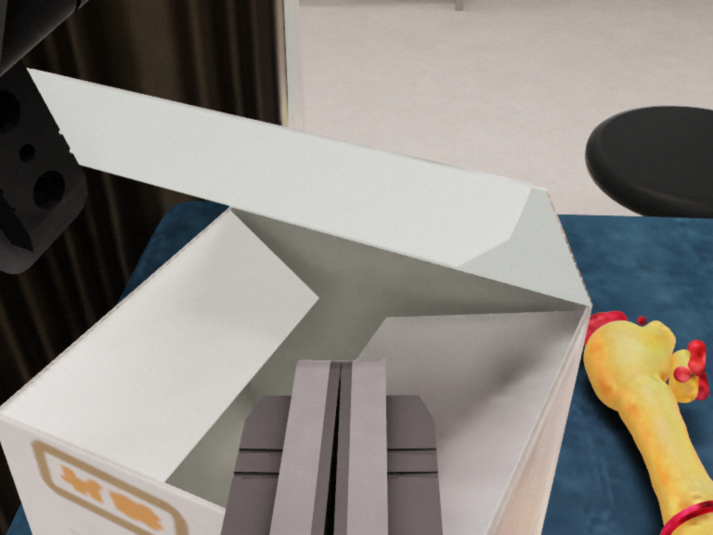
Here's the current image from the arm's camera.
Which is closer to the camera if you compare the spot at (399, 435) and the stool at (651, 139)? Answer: spot at (399, 435)
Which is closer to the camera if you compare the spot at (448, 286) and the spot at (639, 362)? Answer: spot at (448, 286)
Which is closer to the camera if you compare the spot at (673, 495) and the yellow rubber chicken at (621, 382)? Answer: spot at (673, 495)
